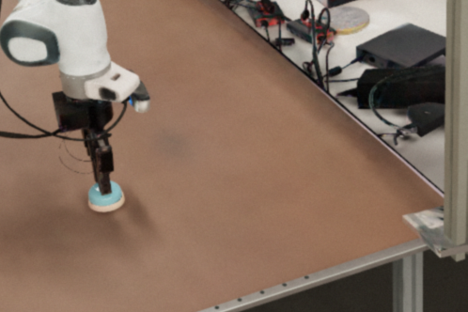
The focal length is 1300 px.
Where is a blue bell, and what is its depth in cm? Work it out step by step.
Pixel: (106, 206)
Opposite edges: (88, 200), (122, 193)
Size in pixels = √((122 - 88)² + (200 - 193)²) = 35 px
True size ≈ 6.2 cm
Distance = focal length × true size / size in pixels = 1300 × 6.2 / 35 = 230.3 cm
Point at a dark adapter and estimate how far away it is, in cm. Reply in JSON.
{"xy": [425, 121], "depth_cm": 237.6}
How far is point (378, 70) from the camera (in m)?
2.484
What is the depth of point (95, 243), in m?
2.238
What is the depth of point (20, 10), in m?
2.157
